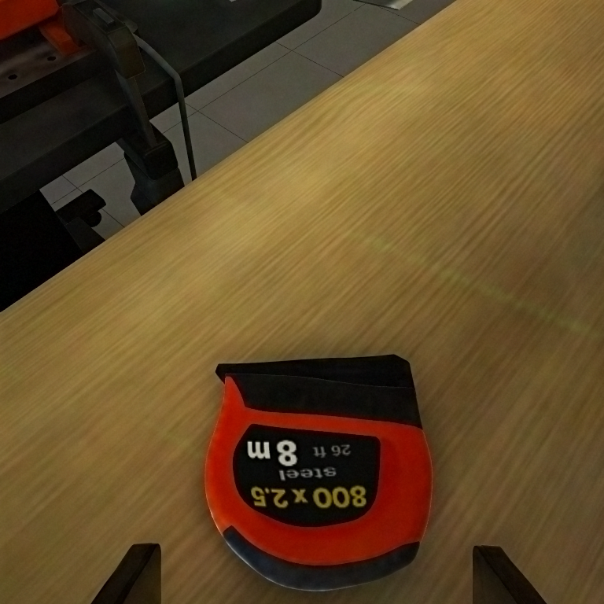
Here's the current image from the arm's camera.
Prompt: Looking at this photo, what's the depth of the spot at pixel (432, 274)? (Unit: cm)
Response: Somewhere near 23.9 cm.

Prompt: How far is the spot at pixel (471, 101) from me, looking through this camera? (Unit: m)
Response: I'd say 0.312 m.

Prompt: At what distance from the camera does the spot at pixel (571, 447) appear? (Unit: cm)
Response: Looks like 19.3 cm.

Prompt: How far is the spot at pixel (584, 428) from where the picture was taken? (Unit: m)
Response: Around 0.197 m.

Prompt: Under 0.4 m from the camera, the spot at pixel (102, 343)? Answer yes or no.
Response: yes

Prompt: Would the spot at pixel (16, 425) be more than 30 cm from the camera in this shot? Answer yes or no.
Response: no

